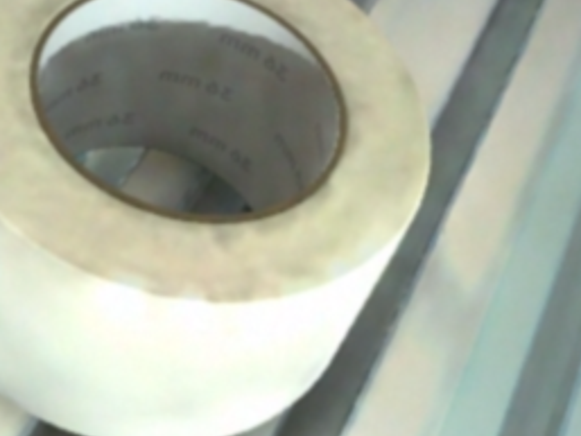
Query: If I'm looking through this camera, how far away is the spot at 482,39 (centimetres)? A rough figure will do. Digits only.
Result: 26
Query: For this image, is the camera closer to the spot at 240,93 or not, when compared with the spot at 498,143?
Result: yes
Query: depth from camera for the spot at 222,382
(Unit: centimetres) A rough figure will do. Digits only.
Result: 16
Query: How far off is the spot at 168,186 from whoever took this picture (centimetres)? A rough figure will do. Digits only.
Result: 20
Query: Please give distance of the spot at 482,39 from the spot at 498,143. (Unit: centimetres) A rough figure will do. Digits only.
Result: 4
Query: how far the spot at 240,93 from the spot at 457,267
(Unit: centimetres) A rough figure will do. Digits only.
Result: 5
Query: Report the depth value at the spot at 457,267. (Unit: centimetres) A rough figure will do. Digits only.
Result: 20
